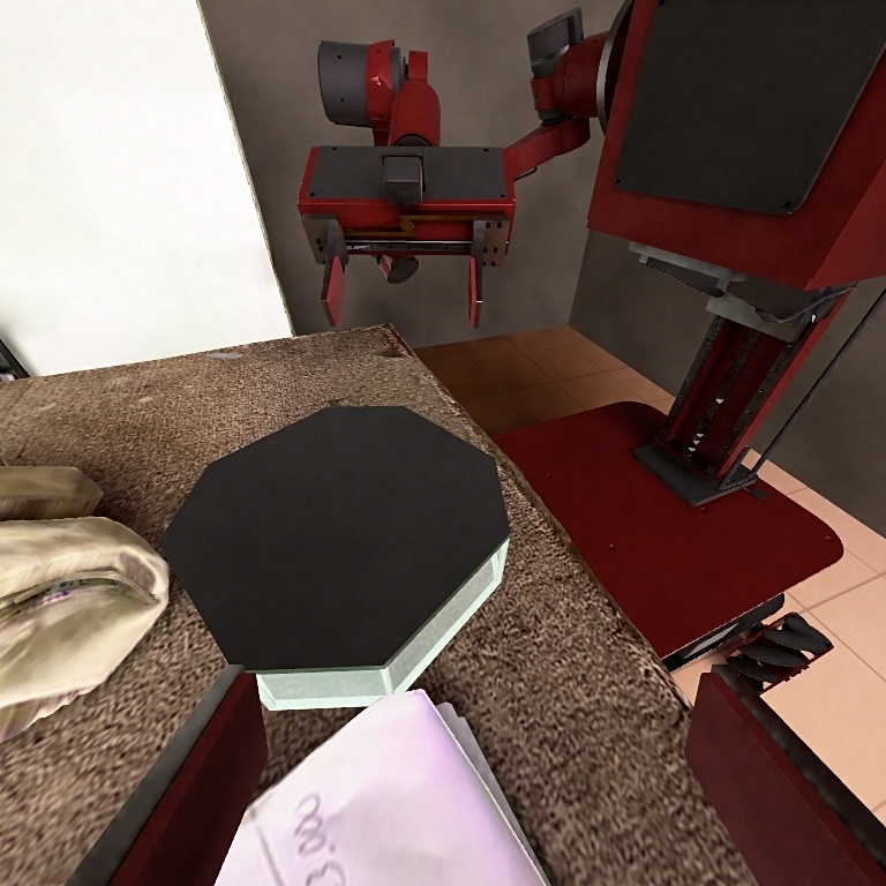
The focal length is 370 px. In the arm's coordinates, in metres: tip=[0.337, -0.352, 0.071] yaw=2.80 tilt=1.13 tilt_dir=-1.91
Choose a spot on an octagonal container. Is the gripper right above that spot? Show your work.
Octagonal container: at (280, 549)
Where the gripper would land: (465, 771)
Gap right in the image ≈ -0.074 m
Gap up in the image ≈ 0.065 m
Image right, in the arm's axes = (cos(yaw), sin(yaw)) = (cos(2.80), sin(2.80)) = (-0.942, 0.335)
Image up, in the arm's axes = (-sin(yaw), cos(yaw)) = (-0.335, -0.942)
Move = gap right * image right + gap up * image up = -0.074 * (-0.942, 0.335) + 0.065 * (-0.335, -0.942) = (0.048, -0.086) m
Goal = tip + move = (0.337, -0.352) + (0.048, -0.086) = (0.385, -0.438) m
Length of the move = sqrt(0.048^2 + (-0.086)^2) = 0.098 m
Lined up (within 0.02 m)? 0.098 >= 0.02, so no
